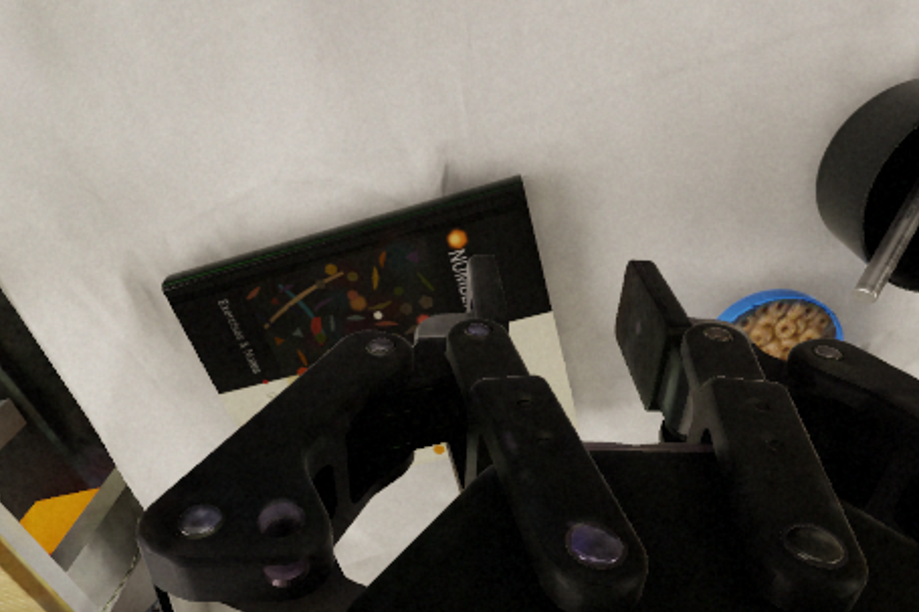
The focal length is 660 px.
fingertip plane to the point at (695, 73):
32.5 cm
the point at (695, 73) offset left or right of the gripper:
right by 14.2 cm
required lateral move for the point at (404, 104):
left
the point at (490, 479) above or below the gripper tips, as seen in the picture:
below
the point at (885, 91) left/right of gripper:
right
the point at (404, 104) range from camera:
45.4 cm
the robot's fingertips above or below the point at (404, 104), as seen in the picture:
below
